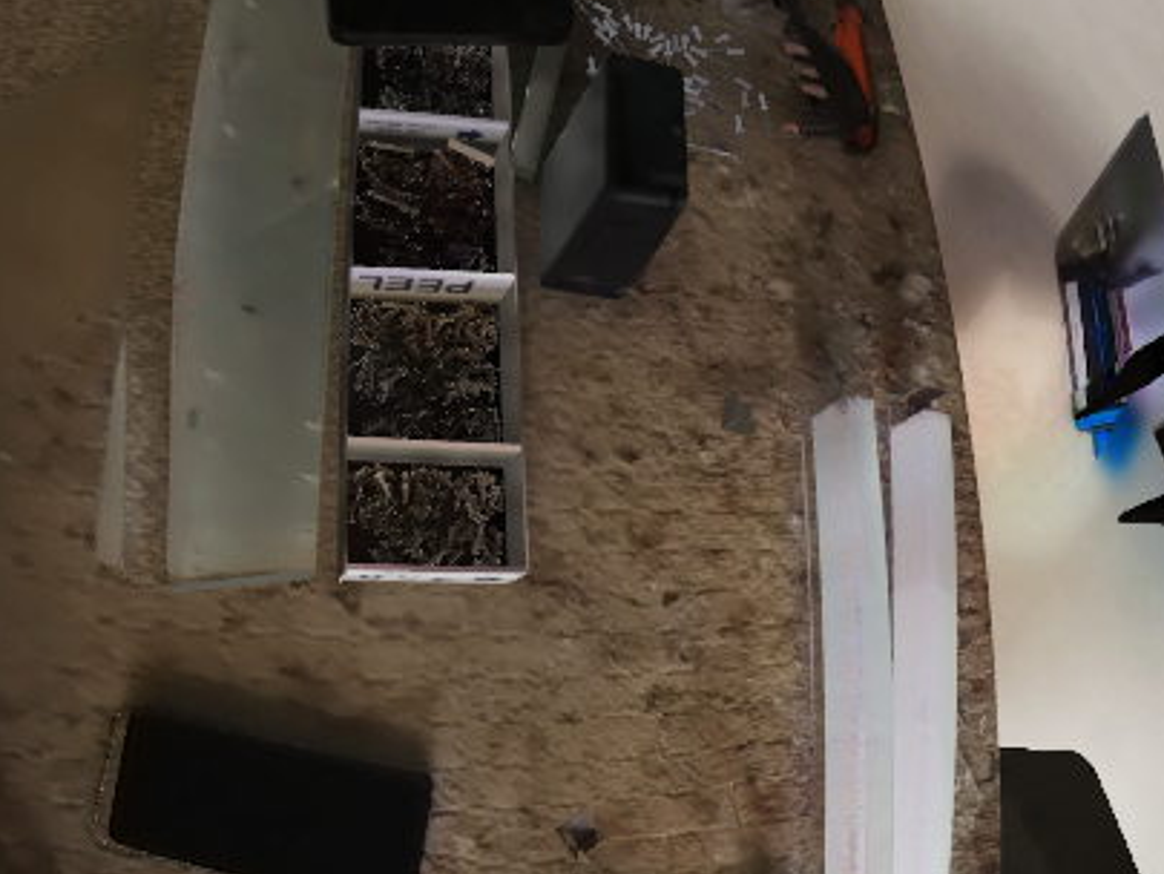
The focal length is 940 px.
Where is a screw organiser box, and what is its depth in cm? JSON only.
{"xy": [513, 527], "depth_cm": 52.7}
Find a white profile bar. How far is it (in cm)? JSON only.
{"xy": [852, 521], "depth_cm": 56.7}
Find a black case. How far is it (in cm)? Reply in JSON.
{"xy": [510, 7], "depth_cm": 59.7}
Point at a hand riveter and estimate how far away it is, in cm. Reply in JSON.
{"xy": [832, 79], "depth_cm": 72.8}
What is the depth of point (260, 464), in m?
0.476
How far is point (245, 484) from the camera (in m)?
0.471
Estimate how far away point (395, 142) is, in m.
0.599
